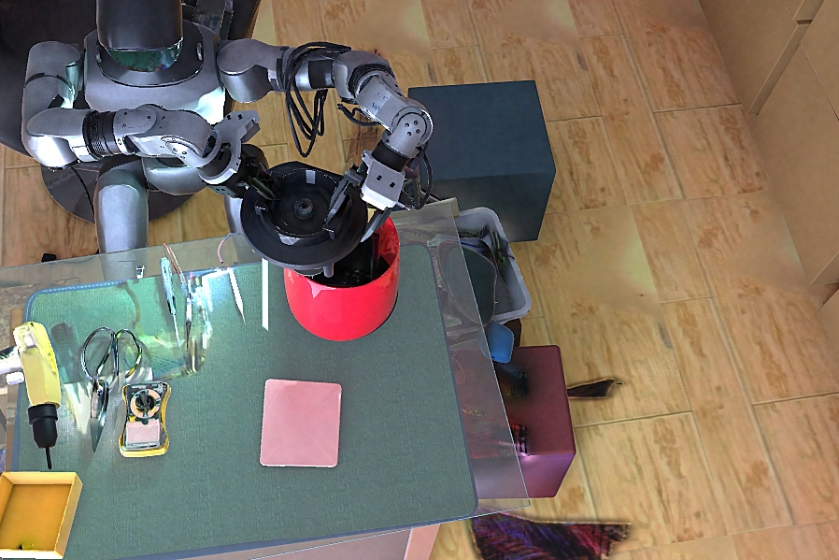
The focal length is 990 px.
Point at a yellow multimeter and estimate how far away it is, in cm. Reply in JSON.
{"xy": [137, 397], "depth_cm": 161.7}
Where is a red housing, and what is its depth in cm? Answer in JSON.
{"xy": [363, 307], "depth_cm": 160.0}
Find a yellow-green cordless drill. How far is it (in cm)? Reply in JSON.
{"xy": [28, 338], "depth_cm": 161.8}
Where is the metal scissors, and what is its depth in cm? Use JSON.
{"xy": [96, 426], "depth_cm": 160.2}
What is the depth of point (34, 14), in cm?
238.0
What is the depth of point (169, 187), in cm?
182.7
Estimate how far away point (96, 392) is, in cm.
163.1
